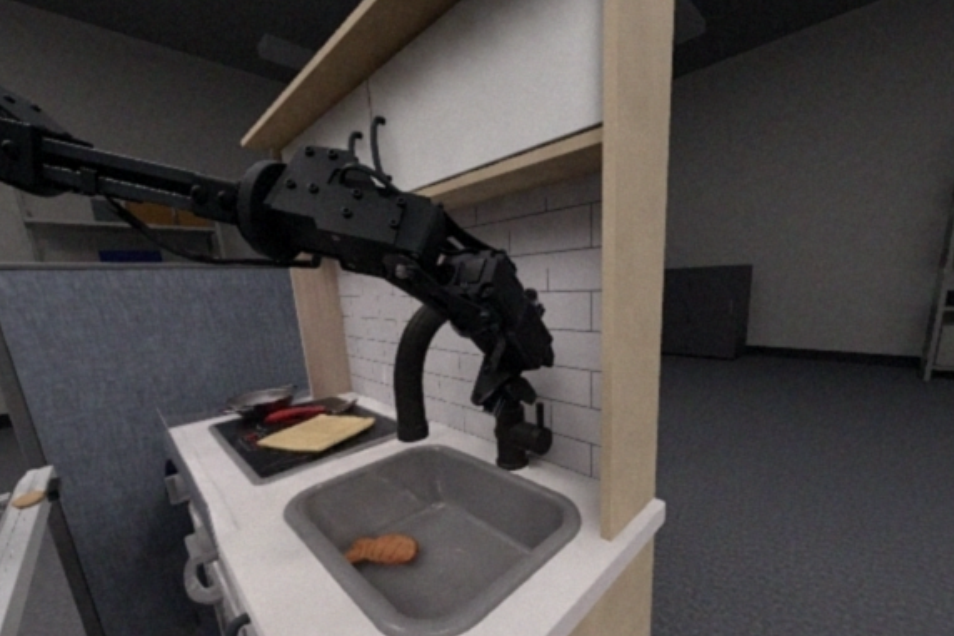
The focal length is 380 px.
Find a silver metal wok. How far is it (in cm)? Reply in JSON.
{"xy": [251, 406], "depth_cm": 58.2}
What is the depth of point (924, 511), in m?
1.315
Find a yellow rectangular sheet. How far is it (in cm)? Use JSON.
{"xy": [322, 436], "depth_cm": 50.2}
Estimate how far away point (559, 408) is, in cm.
39.8
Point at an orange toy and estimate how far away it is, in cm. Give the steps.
Location: (389, 555)
Endpoints: (351, 549), (418, 549)
Size in the image = 418 - 351 = 67 px
Real size ~ 6.8 cm
Depth = focal length * real size / size in the image = 380 * 6.8 / 67 = 38.6 cm
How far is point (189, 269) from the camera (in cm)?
64.6
